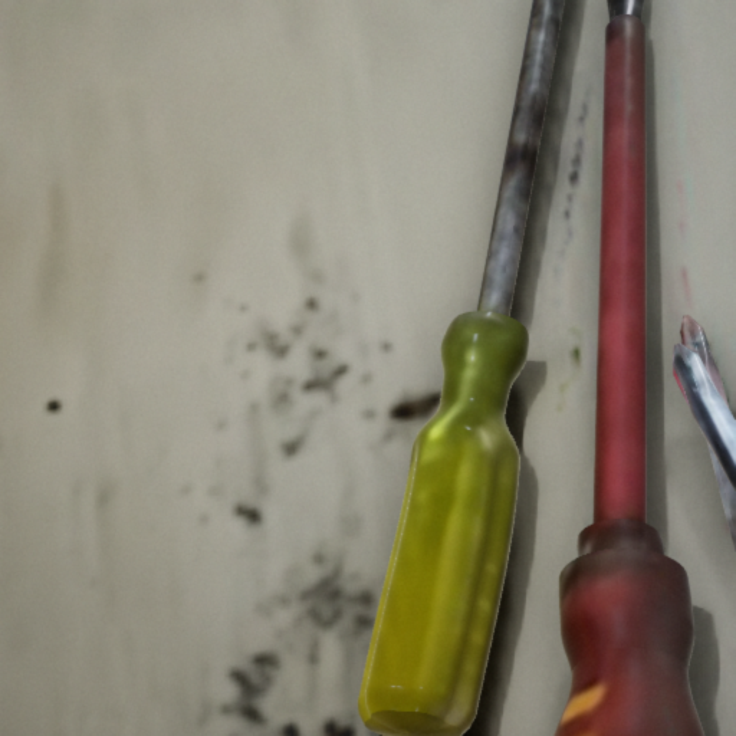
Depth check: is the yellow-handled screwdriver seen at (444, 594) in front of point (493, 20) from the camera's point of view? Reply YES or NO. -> YES
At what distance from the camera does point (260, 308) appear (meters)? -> 0.549 m
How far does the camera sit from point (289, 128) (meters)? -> 0.574 m
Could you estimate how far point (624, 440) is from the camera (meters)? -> 0.492 m
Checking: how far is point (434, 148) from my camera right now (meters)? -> 0.561 m
